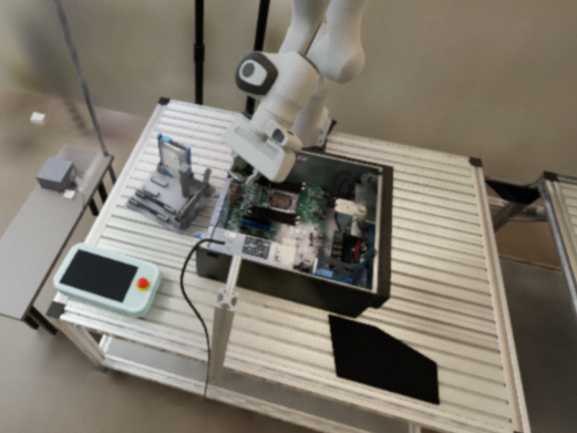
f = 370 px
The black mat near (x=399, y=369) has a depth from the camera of 100cm.
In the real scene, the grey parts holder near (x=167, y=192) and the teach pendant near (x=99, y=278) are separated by 37cm, point to point.
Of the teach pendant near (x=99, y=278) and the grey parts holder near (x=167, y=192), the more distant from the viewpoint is the grey parts holder.
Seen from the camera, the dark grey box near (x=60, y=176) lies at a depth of 136cm.
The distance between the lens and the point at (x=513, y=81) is 189cm.
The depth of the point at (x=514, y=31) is 172cm.
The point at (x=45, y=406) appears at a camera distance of 127cm.
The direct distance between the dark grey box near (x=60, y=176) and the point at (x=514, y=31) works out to 190cm.
